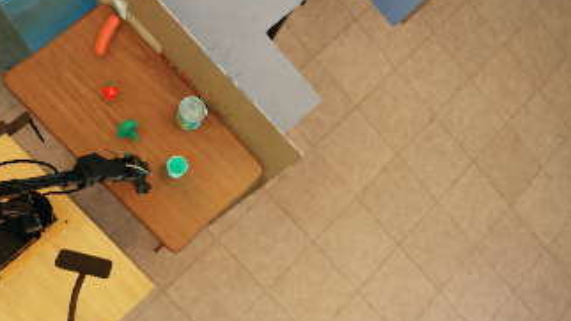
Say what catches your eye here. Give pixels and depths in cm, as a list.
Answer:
- flattened carton (162,36): 123.6 cm

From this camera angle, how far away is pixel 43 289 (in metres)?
1.08

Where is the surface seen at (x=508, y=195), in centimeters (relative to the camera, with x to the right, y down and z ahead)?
(112.1, 19.5, 243.0)

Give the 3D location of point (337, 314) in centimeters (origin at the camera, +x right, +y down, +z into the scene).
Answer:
(23.1, 68.4, 201.6)

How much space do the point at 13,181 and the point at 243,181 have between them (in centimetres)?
61.1

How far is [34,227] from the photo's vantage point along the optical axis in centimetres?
98.5

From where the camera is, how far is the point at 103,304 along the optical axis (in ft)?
3.65

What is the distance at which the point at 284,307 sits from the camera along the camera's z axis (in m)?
1.95

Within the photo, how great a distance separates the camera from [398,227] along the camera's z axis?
86.54 inches

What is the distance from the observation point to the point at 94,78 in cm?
122.5

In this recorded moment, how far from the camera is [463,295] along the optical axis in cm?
223.1

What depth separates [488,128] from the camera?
8.125ft
